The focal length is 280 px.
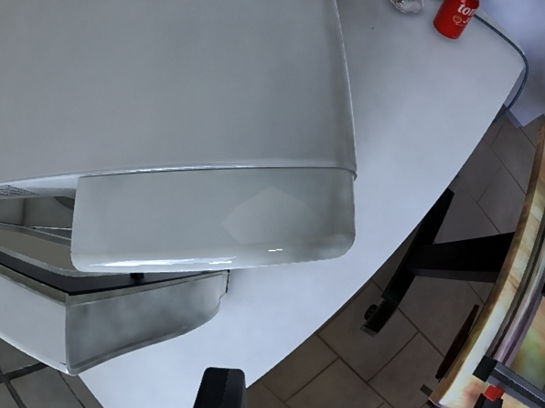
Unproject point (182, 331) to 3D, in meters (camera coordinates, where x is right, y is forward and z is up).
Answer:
(-0.059, 0.167, -0.084)

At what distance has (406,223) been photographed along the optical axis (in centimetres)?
37.9

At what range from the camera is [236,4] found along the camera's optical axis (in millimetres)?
98

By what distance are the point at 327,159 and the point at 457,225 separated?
130.0 centimetres

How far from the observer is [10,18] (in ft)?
0.414

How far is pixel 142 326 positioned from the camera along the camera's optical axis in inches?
5.34

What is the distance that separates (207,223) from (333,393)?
1.239 metres

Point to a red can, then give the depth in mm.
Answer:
[457,18], 374 mm

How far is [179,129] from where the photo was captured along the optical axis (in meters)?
0.089

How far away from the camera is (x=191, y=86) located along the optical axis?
0.300ft

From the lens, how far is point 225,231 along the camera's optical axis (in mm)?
81

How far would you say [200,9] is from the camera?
0.099 metres

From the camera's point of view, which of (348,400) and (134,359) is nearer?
(134,359)

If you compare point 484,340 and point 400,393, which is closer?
point 484,340

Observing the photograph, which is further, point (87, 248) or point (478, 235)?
point (478, 235)

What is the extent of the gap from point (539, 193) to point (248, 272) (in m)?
0.550

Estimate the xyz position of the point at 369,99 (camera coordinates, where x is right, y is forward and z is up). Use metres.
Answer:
(0.158, 0.420, 0.171)

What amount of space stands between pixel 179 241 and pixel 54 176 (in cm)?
6.4
